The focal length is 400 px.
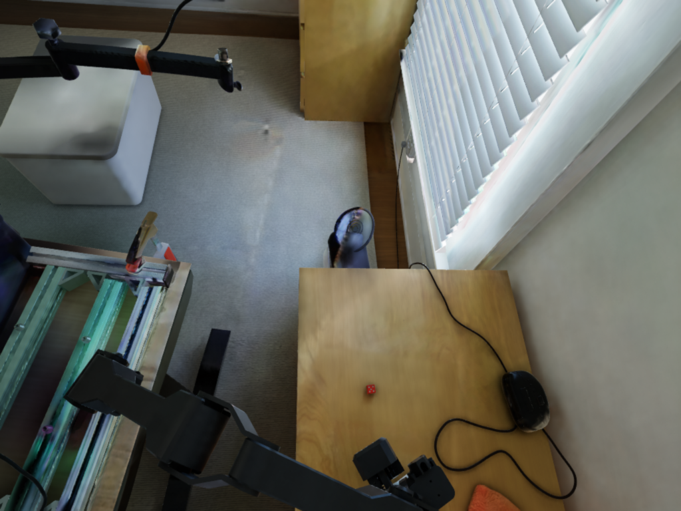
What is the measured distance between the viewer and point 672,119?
541mm

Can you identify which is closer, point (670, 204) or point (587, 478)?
point (670, 204)

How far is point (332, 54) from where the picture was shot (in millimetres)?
1779

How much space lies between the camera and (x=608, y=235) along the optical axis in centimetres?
65.3

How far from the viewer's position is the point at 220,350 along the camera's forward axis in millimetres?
1408

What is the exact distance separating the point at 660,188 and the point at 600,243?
13.3 cm

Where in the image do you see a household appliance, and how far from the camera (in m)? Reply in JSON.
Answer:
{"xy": [341, 244], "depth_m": 1.461}

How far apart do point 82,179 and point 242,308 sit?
0.810 meters

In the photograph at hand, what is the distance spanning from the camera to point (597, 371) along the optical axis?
2.215ft

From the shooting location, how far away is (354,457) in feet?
2.085

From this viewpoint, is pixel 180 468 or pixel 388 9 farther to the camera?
pixel 388 9

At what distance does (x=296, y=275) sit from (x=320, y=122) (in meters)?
0.888

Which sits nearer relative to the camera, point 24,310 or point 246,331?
point 24,310

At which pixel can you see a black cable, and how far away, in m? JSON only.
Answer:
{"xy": [499, 450], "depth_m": 0.743}

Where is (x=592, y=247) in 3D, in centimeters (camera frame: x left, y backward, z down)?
(-43.1, -68.7, -1.3)

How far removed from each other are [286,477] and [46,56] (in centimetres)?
61.9

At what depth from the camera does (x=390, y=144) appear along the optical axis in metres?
2.087

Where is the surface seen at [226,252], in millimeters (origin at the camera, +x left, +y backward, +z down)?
(486, -1716, -13)

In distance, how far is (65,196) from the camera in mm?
1690
